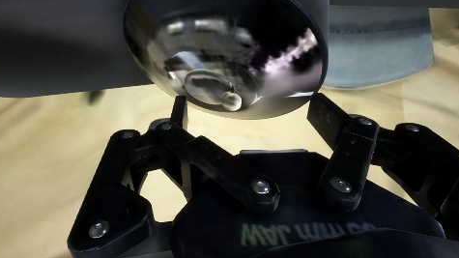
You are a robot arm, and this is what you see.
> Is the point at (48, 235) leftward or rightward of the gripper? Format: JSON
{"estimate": "left"}
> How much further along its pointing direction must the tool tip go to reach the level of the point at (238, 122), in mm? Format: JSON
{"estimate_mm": 234}
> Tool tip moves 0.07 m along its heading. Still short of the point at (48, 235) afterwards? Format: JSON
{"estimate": false}
